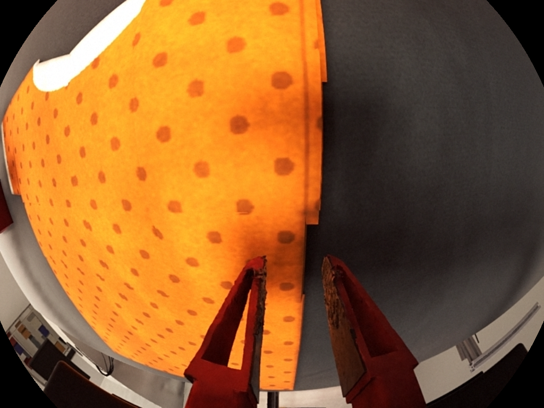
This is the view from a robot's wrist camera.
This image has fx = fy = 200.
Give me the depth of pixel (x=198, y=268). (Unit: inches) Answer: roughly 4.3 inches
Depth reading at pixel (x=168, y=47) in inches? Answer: roughly 2.5 inches
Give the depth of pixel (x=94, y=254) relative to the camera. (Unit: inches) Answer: roughly 4.7 inches
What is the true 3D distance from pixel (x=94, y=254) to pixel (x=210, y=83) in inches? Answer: roughly 6.2 inches
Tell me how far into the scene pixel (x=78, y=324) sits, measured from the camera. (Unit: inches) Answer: roughly 8.2 inches
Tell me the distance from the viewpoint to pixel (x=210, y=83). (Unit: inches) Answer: roughly 2.8 inches
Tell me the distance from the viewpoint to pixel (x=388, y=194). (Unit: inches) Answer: roughly 3.8 inches
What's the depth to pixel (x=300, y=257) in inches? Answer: roughly 4.0 inches
